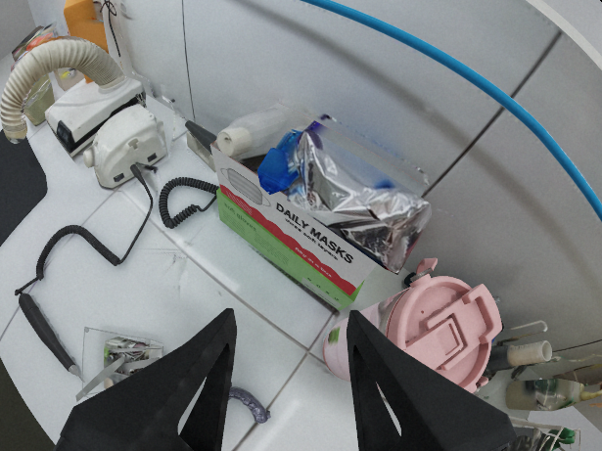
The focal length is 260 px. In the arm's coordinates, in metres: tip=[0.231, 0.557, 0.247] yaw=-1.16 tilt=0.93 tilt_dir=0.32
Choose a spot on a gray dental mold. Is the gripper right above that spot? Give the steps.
Gray dental mold: at (262, 418)
Going straight down, the gripper lands at: (268, 342)
Gap right in the picture ≈ -0.005 m
Gap up in the picture ≈ -0.099 m
Picture right, in the arm's axes = (cos(yaw), sin(yaw)) = (cos(-1.16), sin(-1.16)) = (0.399, -0.917)
Picture up, in the arm's axes = (-sin(yaw), cos(yaw)) = (0.917, 0.399)
Move = gap right * picture right + gap up * picture up = -0.005 * (0.399, -0.917) + (-0.099) * (0.917, 0.399) = (-0.093, -0.035) m
New position = tip + move = (0.231, 0.557) + (-0.093, -0.035) = (0.138, 0.522) m
Distance to move = sqrt((-0.093)^2 + (-0.035)^2) = 0.099 m
Lined up (within 0.02 m)? 0.099 >= 0.02, so no
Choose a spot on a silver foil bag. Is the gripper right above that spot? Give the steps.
Silver foil bag: at (339, 184)
Going straight down, the gripper lands at: (268, 342)
Gap right in the picture ≈ 0.039 m
Gap up in the picture ≈ 0.106 m
Picture right, in the arm's axes = (cos(yaw), sin(yaw)) = (cos(-1.16), sin(-1.16)) = (0.399, -0.917)
Picture up, in the arm's axes = (-sin(yaw), cos(yaw)) = (0.917, 0.399)
Move = gap right * picture right + gap up * picture up = 0.039 * (0.399, -0.917) + 0.106 * (0.917, 0.399) = (0.113, 0.007) m
New position = tip + move = (0.231, 0.557) + (0.113, 0.007) = (0.344, 0.564) m
Distance to move = sqrt(0.113^2 + 0.007^2) = 0.113 m
Lined up (within 0.02 m)? 0.113 >= 0.02, so no
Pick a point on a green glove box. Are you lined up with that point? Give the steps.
Green glove box: at (245, 229)
Going straight down, the gripper lands at: (268, 342)
Gap right in the picture ≈ -0.040 m
Gap up in the picture ≈ 0.145 m
Picture right, in the arm's axes = (cos(yaw), sin(yaw)) = (cos(-1.16), sin(-1.16)) = (0.399, -0.917)
Picture up, in the arm's axes = (-sin(yaw), cos(yaw)) = (0.917, 0.399)
Move = gap right * picture right + gap up * picture up = -0.040 * (0.399, -0.917) + 0.145 * (0.917, 0.399) = (0.117, 0.095) m
New position = tip + move = (0.231, 0.557) + (0.117, 0.095) = (0.348, 0.652) m
Distance to move = sqrt(0.117^2 + 0.095^2) = 0.151 m
Lined up (within 0.02 m)? 0.151 >= 0.02, so no
